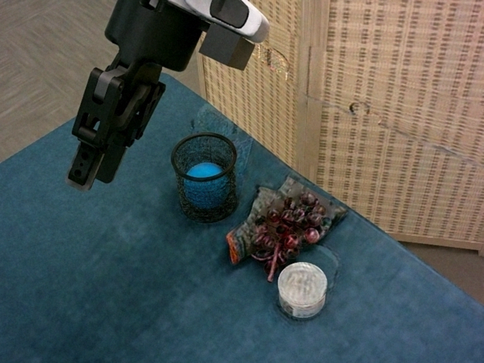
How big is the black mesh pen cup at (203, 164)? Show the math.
True size ≈ 12.6 cm
Edges: (203, 132), (203, 223)
Size in the image = 223 - 132 = 91 px
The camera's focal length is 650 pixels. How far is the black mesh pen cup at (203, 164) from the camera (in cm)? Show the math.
Distance from the camera = focal length * true size / size in the image = 650 * 12.6 / 91 = 90.0 cm
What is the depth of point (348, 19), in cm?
124.9
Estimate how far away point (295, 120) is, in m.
1.519
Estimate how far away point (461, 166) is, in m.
1.491
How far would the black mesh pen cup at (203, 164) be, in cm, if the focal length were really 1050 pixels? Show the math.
Distance from the camera = focal length * true size / size in the image = 1050 * 12.6 / 91 = 145.4 cm
